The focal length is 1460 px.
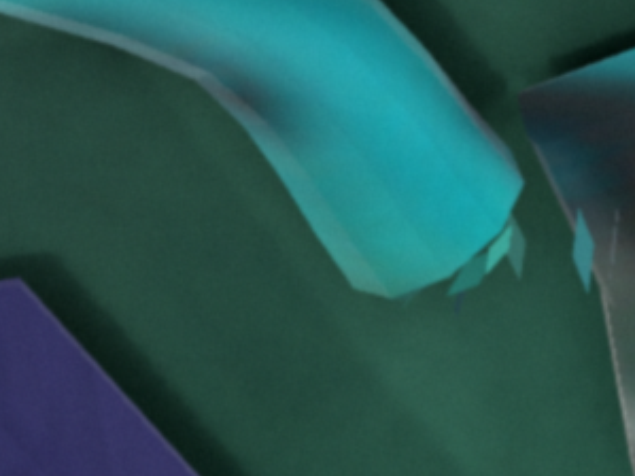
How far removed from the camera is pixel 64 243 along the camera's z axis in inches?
5.16

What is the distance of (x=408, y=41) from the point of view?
109 mm

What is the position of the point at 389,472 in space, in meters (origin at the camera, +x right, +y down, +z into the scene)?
(0.007, 0.024, 0.149)

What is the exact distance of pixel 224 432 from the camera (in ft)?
0.476

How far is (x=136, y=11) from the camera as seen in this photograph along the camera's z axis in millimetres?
101

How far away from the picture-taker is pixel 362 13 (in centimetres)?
10.5

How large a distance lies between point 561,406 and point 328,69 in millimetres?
54

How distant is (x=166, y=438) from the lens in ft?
0.478

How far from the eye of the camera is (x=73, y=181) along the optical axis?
0.417 feet

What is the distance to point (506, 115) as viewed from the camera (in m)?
0.123

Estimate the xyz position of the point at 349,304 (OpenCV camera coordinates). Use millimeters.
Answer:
(3, 6, 135)

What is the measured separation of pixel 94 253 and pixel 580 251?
0.149ft

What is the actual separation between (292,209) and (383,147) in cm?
2.4

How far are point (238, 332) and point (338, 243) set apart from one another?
2.7cm

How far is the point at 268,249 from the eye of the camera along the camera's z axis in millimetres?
132

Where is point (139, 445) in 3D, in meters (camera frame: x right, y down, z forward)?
(-0.017, 0.019, 0.135)

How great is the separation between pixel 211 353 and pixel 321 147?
38 mm
